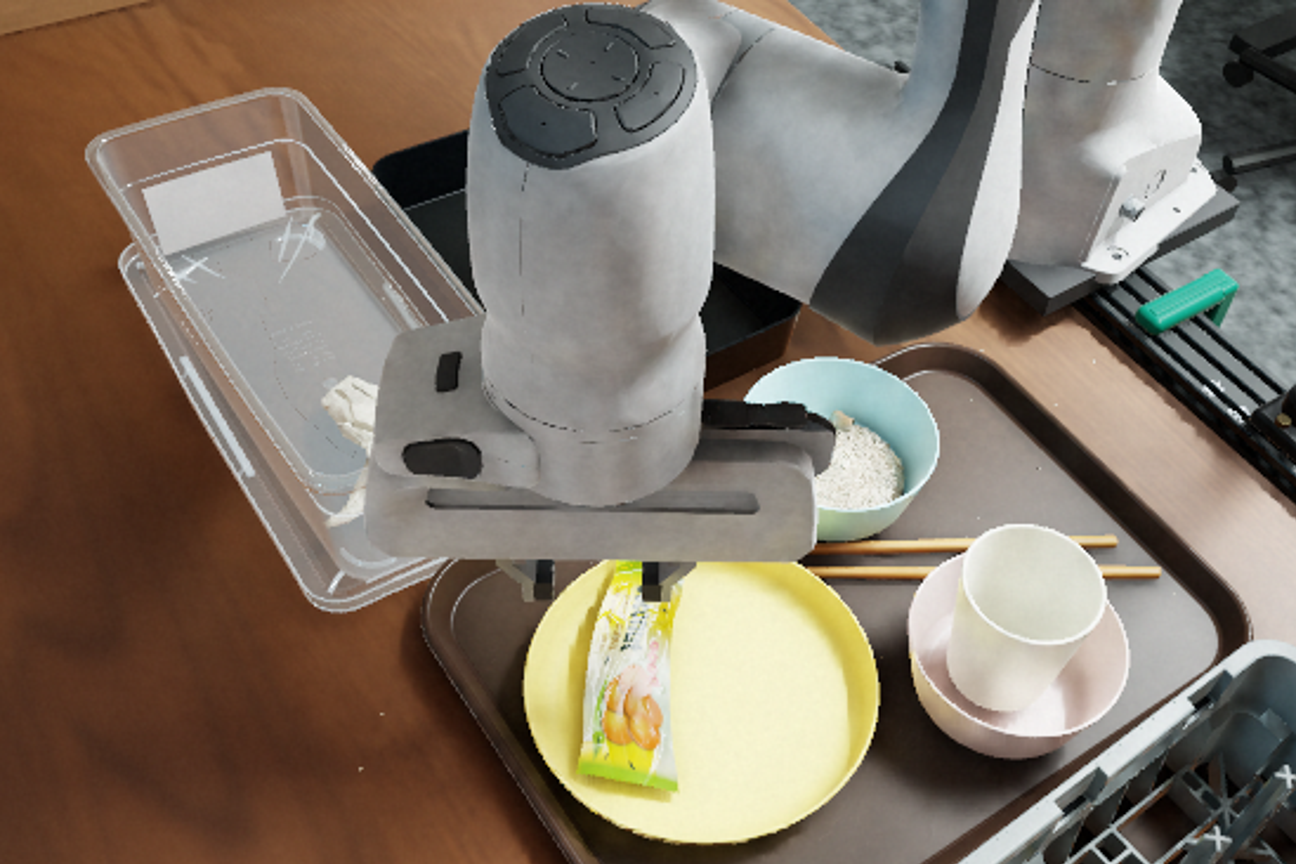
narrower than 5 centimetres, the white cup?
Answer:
no
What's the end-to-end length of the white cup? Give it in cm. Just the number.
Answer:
10.1
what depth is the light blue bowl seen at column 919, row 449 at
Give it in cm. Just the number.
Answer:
81.9
